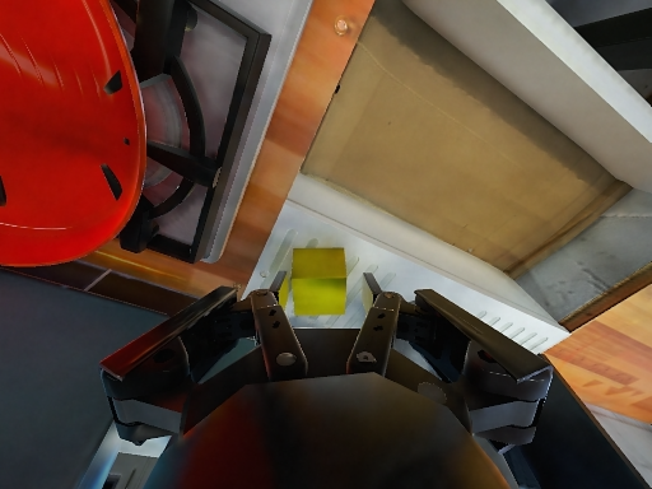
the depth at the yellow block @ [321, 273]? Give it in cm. 17.1
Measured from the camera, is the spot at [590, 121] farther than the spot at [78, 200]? yes
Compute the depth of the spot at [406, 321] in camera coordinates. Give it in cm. 12.0
